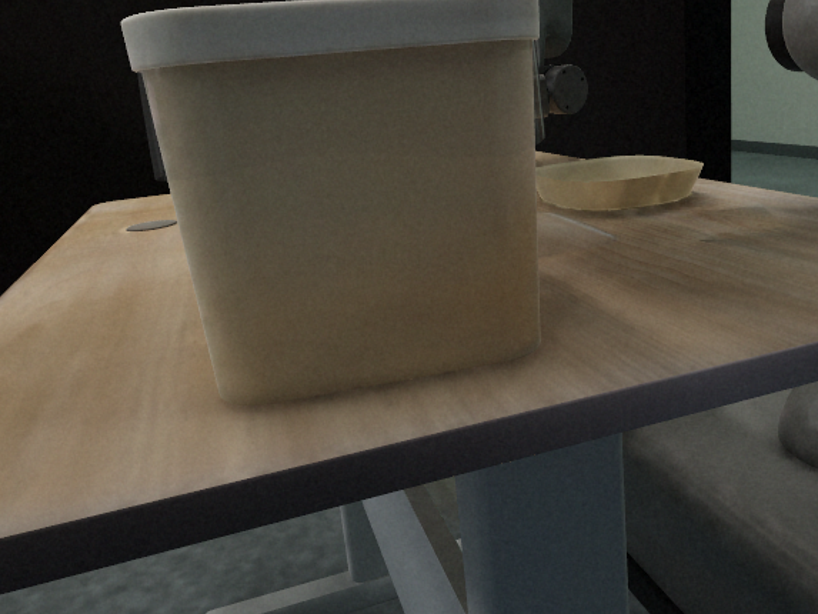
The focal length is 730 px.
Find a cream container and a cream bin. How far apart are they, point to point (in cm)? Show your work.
Cream container: at (471, 87), depth ≈ 27.4 cm
Cream bin: at (381, 297), depth ≈ 28.8 cm
Difference in the image plane ≈ 8.7 cm
Depth difference = 28.8 - 27.4 = 1.4 cm
Straight-line distance = √(difference in the image plane² + depth difference²) = √(8.7² + 1.4²) = 8.8 cm
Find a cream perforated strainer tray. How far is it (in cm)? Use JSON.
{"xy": [624, 176], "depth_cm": 70.2}
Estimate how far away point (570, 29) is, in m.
0.93
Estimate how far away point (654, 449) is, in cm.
87.7
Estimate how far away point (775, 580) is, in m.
0.67
